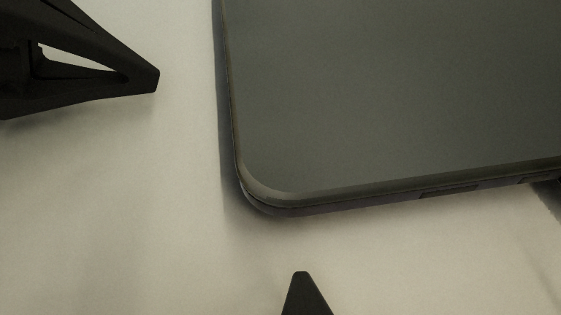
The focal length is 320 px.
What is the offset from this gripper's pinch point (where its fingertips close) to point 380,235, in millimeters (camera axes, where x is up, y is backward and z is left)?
(8, -33, -37)

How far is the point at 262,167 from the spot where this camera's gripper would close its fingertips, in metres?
0.050

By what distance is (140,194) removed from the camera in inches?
5.97

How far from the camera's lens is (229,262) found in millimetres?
131

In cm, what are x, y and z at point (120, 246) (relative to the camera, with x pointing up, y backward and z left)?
(-3.8, -13.6, 6.9)

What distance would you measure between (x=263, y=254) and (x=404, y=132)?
0.274 feet

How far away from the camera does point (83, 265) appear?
0.131 metres

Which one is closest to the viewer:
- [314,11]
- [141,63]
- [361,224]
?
[361,224]

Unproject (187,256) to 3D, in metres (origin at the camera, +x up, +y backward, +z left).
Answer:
(-0.042, -0.133, 0.039)

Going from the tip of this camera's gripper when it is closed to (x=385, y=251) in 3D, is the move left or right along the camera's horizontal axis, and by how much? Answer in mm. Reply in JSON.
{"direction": "right", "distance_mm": 38}

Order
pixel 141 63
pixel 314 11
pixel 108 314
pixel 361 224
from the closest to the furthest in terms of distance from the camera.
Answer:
pixel 108 314
pixel 361 224
pixel 141 63
pixel 314 11

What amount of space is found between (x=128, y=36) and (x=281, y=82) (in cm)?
14.4

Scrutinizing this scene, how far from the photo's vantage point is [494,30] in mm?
196

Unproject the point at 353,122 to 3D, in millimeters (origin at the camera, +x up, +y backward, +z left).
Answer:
(16, -149, -35)

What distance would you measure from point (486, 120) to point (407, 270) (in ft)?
0.265

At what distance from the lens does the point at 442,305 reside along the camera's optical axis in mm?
120

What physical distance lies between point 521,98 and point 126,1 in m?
0.296

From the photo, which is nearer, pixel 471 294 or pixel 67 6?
pixel 471 294

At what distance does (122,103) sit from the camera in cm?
19.1

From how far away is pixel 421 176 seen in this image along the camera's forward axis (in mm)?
130

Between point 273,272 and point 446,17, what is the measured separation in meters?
0.194

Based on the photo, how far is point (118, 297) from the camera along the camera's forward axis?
4.84 inches

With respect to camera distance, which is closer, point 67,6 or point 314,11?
point 67,6

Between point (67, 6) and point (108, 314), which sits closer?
point (108, 314)

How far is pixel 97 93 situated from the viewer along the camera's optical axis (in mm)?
171
